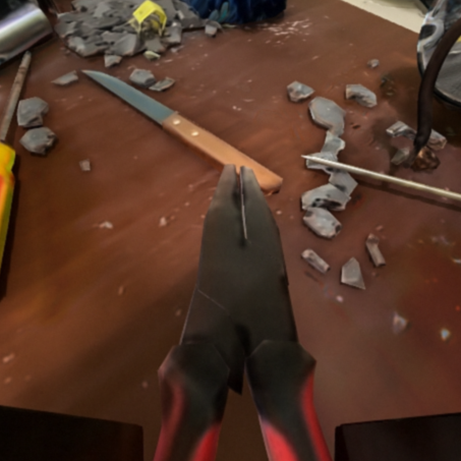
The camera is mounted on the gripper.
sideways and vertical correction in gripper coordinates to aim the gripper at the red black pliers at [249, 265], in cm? right 0.6 centimeters, up 4.8 centimeters
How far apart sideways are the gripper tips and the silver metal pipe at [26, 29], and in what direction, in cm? left 20.6 centimeters
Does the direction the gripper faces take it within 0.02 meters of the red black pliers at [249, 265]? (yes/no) no
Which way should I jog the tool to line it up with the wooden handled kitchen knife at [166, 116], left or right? left
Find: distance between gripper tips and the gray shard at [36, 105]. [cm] around 28.2 centimeters
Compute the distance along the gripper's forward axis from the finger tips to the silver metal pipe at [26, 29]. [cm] around 19.5 centimeters
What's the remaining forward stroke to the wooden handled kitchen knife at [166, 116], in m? around 0.150 meters
